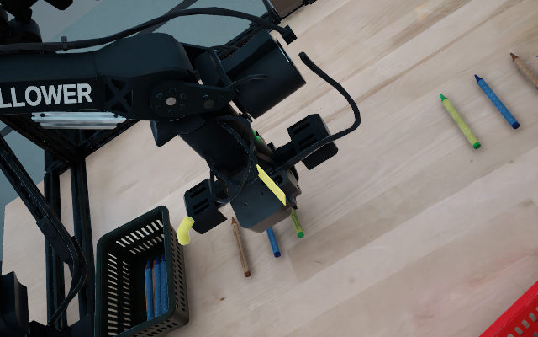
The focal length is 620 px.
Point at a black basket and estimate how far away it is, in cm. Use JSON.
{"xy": [176, 280], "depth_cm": 74.2}
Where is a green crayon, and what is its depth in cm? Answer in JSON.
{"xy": [295, 217], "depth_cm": 71.1}
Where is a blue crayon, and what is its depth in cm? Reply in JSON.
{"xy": [159, 288], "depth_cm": 77.3}
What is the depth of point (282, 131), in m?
0.83
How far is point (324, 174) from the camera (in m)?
0.75
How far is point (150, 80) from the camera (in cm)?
51.4
